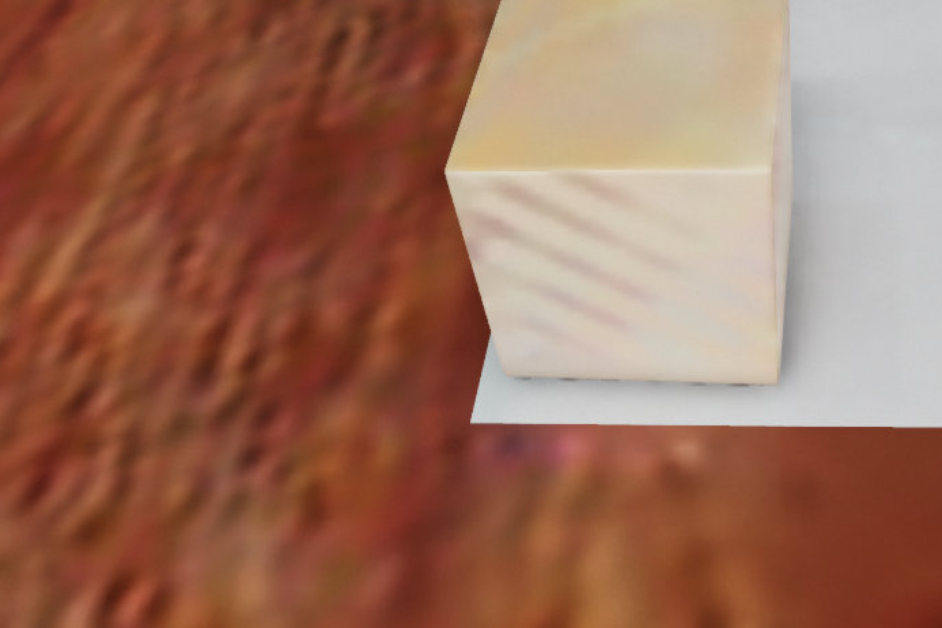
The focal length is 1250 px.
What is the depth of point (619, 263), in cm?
11.9
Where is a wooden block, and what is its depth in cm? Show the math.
Position in the image: (670, 94)
Edges: (447, 180), (792, 180)
Apparent span = 792 - 447 = 345 px
Actual span ≈ 3.5 cm
Distance from the camera = focal length · actual span / apparent span = 1250 · 3.5 / 345 = 12.7 cm
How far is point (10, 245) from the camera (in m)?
0.164
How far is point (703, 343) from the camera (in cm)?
12.6
